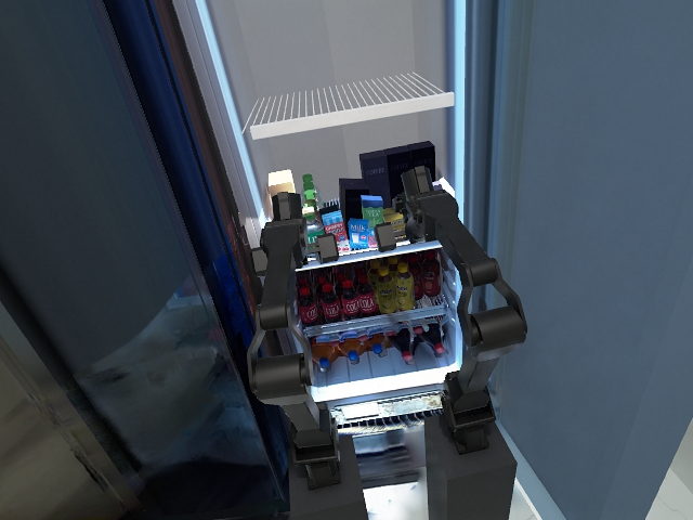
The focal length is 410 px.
Query: Depth estimate for the blue milk carton at [358, 239], please. (Unit: meters)
Result: About 1.040 metres
Query: Is point [60, 89] or is the red capped cola bottle at [352, 304] the farther one from the camera?
Result: The red capped cola bottle at [352, 304]
Query: Depth to point [134, 62], please. (Unit: meters)
Result: About 0.632 metres
Query: Estimate the camera's range to point [631, 126]. (Unit: meters)
Result: About 0.500 metres
Query: If you stretched a string from the red capped cola bottle at [352, 304] straight to point [507, 404], how long would it be? (Unit: meters)
Result: About 0.472 metres
Query: Please report the distance between the lens and point [507, 404]. (Unit: meters)
Result: About 1.032 metres
